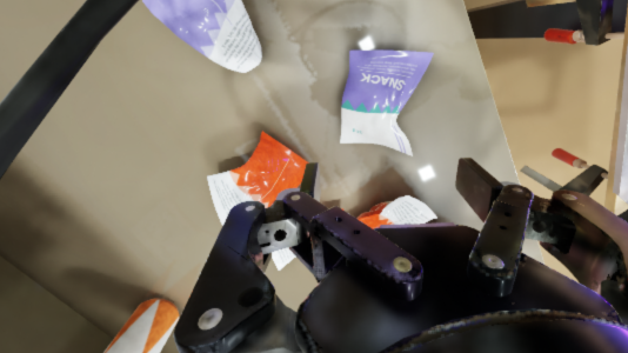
The distance between the camera and the spot at x=401, y=104 comes out to 9.6 inches.
The lateral correction needed for the spot at x=442, y=194 is to the right.
The remaining forward travel before the fingers are even with the spot at x=442, y=194 is 4.2 inches.
Relative to the jaws, the side-to-side position of the spot at x=401, y=104 is 1.2 inches to the right.
Compared with the fingertips, the spot at x=323, y=190 sits off to the side by 1.9 inches to the left.
